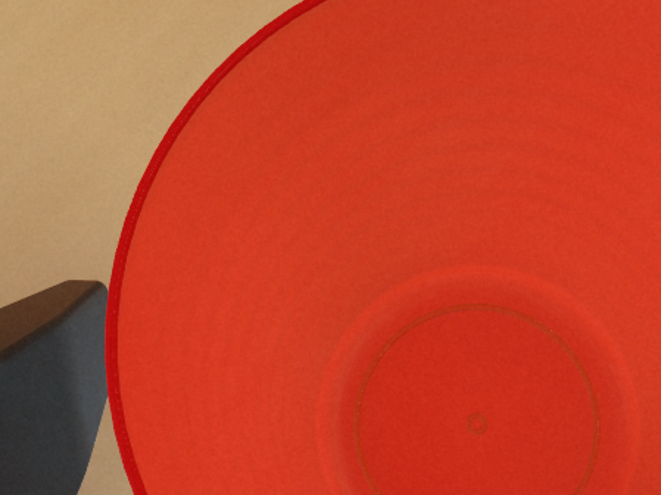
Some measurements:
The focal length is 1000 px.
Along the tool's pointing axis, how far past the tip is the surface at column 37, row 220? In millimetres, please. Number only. 68
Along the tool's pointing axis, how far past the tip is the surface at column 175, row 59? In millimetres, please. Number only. 89
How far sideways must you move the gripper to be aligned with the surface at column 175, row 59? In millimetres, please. left: 55
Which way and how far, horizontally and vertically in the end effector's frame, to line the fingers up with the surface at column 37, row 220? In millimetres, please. left: 78, then down: 14
